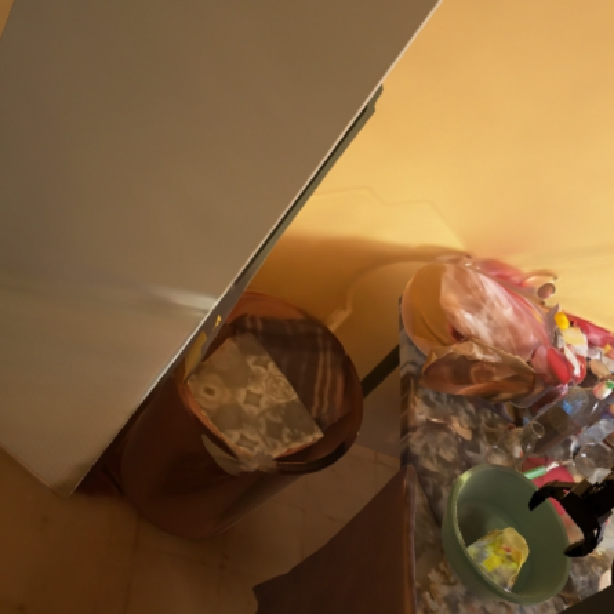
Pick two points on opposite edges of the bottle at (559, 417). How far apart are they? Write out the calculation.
Physical size ~ 7.6 cm
Opposite edges: (550, 406), (572, 434)
Apparent size = sqrt((572 - 550)**2 + (434 - 406)**2) = 36 px
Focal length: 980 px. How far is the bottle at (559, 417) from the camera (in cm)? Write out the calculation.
Distance from the camera = focal length * physical size / apparent size = 980 * 7.6 / 36 = 206.9 cm
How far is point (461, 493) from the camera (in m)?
1.99
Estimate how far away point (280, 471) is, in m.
2.11
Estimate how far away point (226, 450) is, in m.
2.07
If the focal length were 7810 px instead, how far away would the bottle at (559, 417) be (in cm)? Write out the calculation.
Distance from the camera = focal length * physical size / apparent size = 7810 * 7.6 / 36 = 1648.8 cm
